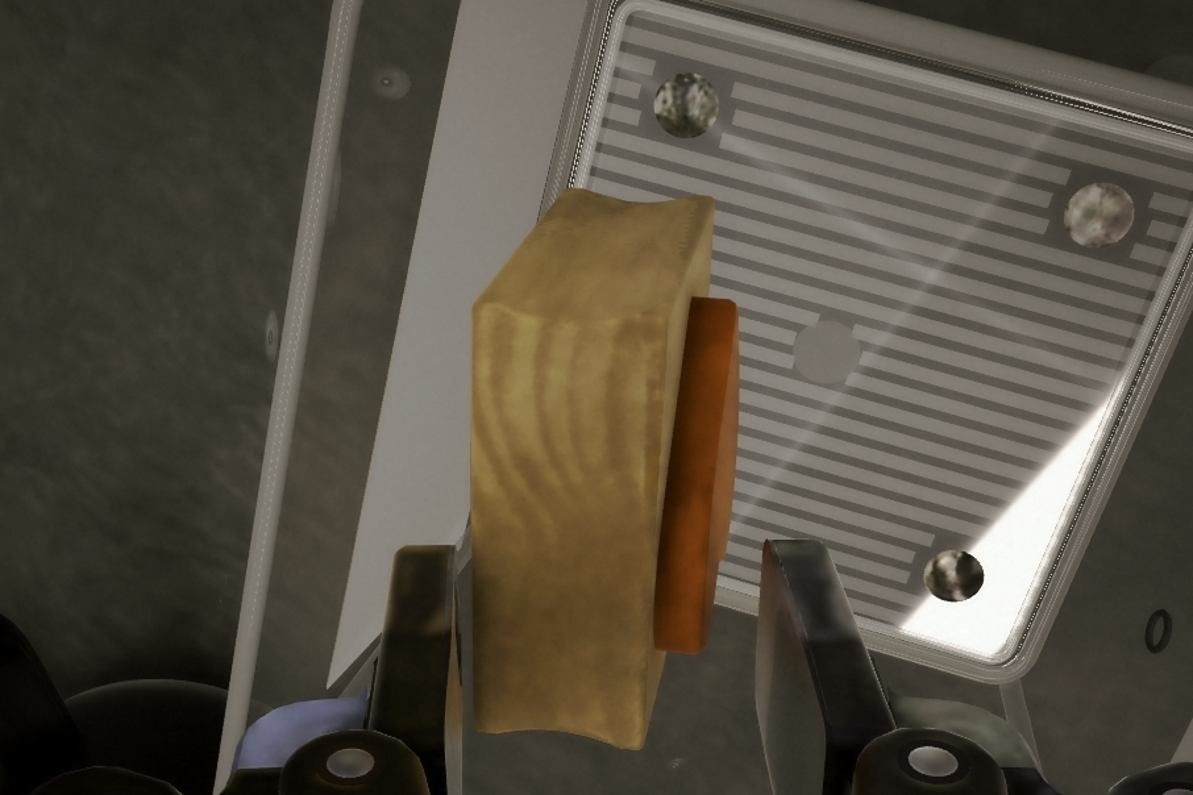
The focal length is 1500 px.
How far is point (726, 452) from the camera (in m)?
0.173
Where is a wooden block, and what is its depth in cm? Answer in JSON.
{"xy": [647, 410], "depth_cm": 14.8}
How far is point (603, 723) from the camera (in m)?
0.165
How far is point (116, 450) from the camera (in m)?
0.231
